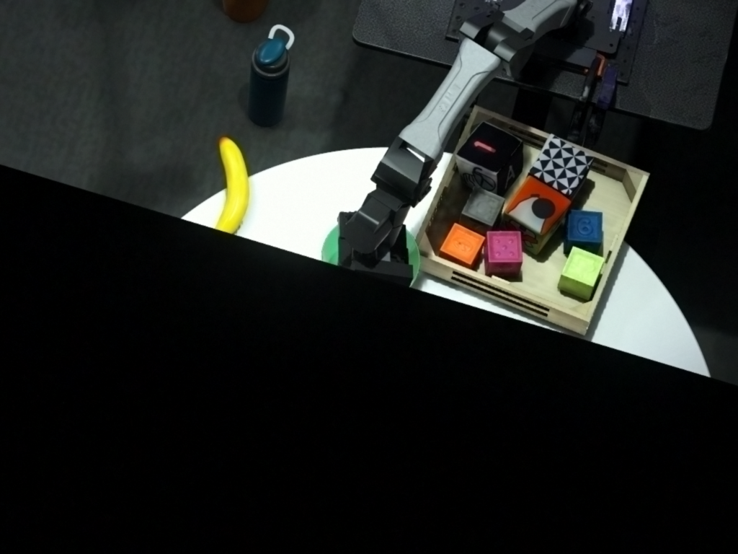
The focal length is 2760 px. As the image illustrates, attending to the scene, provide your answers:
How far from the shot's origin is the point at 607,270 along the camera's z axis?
429.7 cm

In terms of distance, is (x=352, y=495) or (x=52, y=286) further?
(x=352, y=495)

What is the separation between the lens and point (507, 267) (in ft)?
14.125

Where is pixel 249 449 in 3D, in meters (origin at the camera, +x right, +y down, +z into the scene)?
(-0.116, 0.165, 2.655)

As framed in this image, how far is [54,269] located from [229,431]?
304 mm

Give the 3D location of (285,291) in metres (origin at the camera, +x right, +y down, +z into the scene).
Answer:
(-0.070, 0.012, 2.305)

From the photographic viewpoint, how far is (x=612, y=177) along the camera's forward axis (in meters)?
4.411

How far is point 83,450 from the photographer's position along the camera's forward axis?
109.95 inches

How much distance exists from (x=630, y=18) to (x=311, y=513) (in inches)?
75.57

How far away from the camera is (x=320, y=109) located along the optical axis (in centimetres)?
526.6

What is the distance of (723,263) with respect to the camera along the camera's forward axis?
519.3 cm

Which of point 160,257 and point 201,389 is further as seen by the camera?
point 201,389

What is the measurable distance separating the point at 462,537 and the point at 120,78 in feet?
8.859

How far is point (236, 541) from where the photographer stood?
9.529 feet

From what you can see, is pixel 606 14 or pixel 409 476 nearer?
pixel 409 476

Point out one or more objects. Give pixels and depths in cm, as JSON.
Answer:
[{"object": "orange-red picture block", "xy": [544, 210], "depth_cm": 429.5}, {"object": "magenta block", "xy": [504, 260], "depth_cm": 428.8}, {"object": "lime green block", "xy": [580, 275], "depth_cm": 428.7}, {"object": "drinking bottle", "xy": [264, 86], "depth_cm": 508.9}, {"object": "large cube", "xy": [481, 155], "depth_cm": 432.4}]

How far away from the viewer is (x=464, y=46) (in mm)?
4057

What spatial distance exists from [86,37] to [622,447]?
306.1 centimetres
